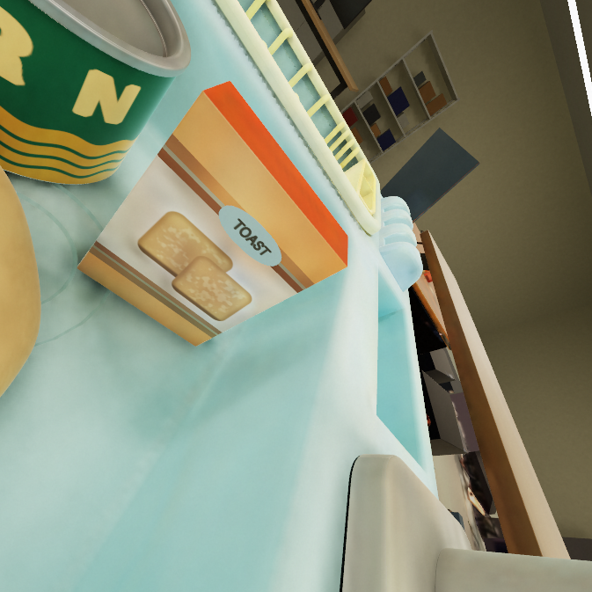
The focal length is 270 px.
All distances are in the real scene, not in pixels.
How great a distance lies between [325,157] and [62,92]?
10.2 cm

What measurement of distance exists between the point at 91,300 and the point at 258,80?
0.378 feet

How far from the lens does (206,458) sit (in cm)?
6.8

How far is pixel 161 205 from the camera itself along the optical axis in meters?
0.07

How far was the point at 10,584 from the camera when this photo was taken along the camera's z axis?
0.05 m

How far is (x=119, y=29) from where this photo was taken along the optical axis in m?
0.08

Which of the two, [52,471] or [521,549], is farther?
[521,549]

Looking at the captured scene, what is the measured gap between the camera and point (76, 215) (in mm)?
95

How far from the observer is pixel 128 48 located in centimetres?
6.6

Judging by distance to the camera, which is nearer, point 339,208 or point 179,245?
point 179,245

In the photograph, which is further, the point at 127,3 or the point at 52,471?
the point at 127,3

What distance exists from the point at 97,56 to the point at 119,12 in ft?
0.10

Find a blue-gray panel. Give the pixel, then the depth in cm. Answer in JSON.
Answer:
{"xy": [434, 181], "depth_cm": 73.8}

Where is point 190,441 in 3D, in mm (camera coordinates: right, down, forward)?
(-31, 43, 78)

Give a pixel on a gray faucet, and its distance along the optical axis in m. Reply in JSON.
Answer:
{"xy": [388, 532], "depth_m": 0.048}

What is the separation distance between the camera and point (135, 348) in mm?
91

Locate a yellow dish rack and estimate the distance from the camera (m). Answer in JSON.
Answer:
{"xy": [355, 183], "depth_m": 0.168}

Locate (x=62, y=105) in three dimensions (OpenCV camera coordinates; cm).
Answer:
(-6.1, -4.9, 7.0)

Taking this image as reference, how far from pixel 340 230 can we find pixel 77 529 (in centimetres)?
10.1

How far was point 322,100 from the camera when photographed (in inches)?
8.46
